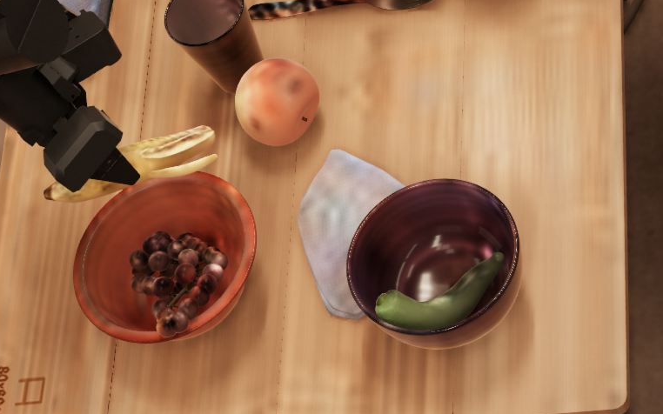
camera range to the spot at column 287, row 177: 185 cm
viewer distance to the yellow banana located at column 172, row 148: 174 cm
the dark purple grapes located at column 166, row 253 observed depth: 178 cm
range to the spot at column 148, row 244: 181 cm
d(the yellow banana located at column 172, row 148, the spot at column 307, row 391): 23 cm
